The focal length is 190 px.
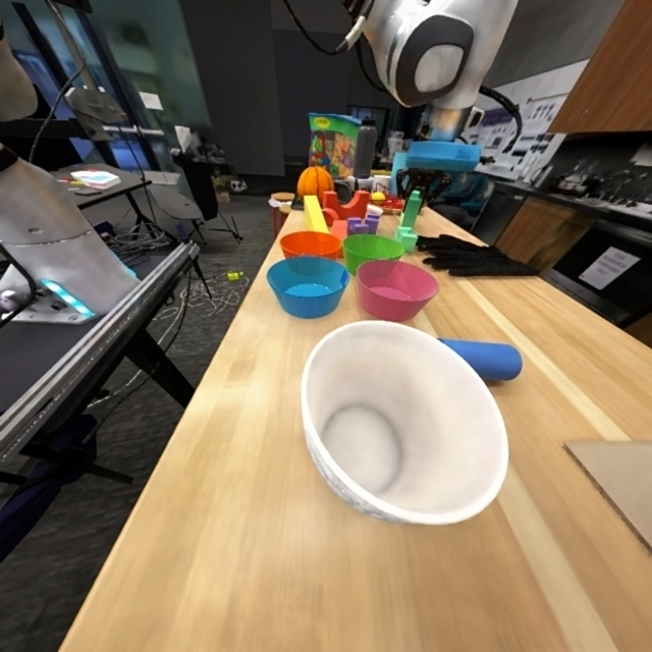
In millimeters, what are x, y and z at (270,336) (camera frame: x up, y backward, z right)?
(-14, -247, -73)

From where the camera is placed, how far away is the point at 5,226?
0.920 feet

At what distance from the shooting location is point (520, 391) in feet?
0.68

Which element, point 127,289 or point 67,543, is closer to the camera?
point 127,289

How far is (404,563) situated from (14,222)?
617 mm

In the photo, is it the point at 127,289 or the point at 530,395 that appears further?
the point at 127,289

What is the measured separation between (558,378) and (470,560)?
0.23 metres

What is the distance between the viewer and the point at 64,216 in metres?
0.31

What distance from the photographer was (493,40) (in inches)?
11.31

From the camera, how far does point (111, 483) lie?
0.86m

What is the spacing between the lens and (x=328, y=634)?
0.10m

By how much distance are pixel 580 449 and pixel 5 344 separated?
791 mm

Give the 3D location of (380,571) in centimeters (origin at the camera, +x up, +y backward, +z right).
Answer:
(-14.9, -11.5, 3.3)

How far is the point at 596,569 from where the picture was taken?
0.391 ft

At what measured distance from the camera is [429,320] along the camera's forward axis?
286 millimetres

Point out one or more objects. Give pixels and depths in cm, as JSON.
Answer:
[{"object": "black glove", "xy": [449, 242], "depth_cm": 49.5}, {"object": "blue bowl", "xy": [321, 280], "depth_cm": 33.3}, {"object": "orange bowl", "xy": [315, 240], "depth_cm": 41.1}, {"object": "pink bowl", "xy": [379, 286], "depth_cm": 34.3}]

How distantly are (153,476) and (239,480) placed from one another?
0.213 feet

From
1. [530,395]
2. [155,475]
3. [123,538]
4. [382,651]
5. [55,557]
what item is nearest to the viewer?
[382,651]
